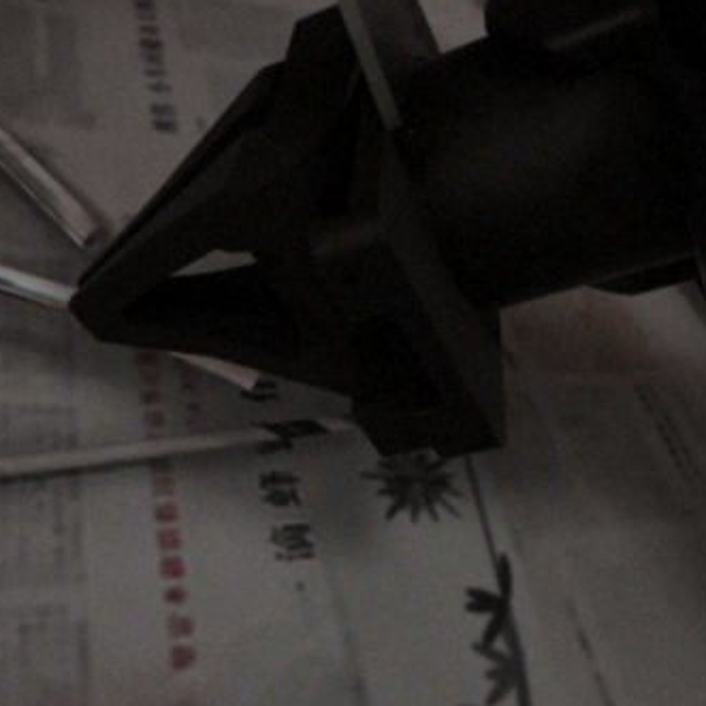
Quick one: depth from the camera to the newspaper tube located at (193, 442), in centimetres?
around 23.5 cm
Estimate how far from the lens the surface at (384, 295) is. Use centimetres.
around 15.4 cm
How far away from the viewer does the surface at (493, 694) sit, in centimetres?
around 22.1 cm
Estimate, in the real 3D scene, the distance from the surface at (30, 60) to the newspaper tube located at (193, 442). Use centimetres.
around 19.2 cm
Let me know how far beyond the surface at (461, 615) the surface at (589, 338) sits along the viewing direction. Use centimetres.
around 8.3 cm
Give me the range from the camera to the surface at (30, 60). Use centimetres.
around 34.1 cm
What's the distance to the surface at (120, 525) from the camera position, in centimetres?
around 22.2 cm
